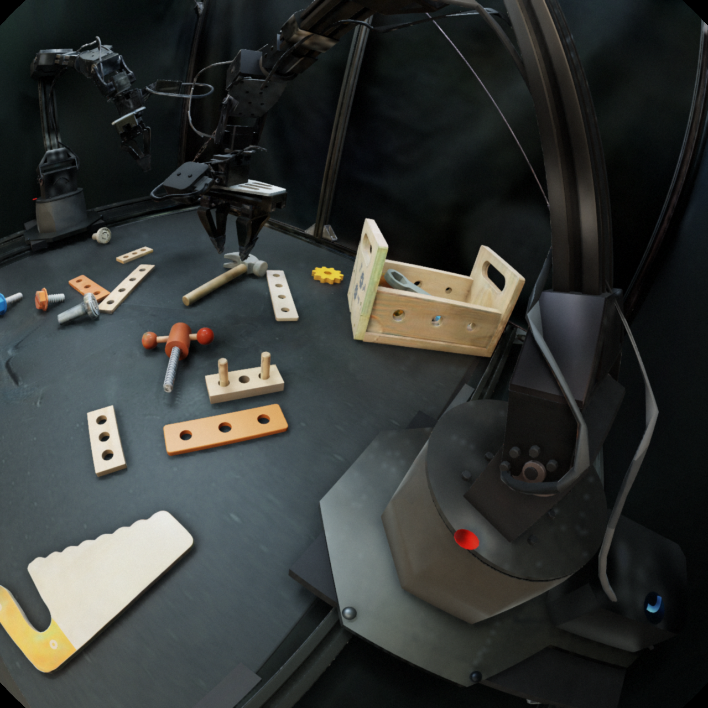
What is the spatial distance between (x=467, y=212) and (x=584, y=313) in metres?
0.488

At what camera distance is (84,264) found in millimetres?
455

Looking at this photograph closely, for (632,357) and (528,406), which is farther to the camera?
(632,357)

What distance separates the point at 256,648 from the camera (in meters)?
0.140

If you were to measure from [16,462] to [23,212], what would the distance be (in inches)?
31.94

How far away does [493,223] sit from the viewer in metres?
0.497

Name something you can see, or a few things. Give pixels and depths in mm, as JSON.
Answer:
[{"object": "long wooden strip", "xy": [113, 298], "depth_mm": 381}, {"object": "wooden handled hammer", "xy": [201, 291], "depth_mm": 422}, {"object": "orange strip", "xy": [247, 418], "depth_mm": 282}, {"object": "light wooden flat strip", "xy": [278, 303], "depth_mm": 451}, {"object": "wooden toolbox", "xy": [487, 298], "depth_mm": 462}]

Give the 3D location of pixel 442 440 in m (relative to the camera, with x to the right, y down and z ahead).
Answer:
(0.048, 0.047, 0.172)

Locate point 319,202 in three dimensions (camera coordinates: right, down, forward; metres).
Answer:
(-0.070, -0.311, 0.634)

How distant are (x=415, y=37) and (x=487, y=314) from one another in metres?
0.518

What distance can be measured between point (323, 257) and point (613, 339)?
58.6 centimetres

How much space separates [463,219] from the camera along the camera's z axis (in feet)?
1.717

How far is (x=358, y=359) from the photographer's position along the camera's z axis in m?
0.396

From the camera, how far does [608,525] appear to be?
0.099 metres

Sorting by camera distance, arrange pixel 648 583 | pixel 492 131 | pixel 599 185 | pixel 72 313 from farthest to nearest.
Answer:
pixel 492 131, pixel 72 313, pixel 648 583, pixel 599 185

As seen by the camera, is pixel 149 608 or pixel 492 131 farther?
pixel 492 131

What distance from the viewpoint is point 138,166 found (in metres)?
0.721

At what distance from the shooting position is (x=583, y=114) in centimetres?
8.1
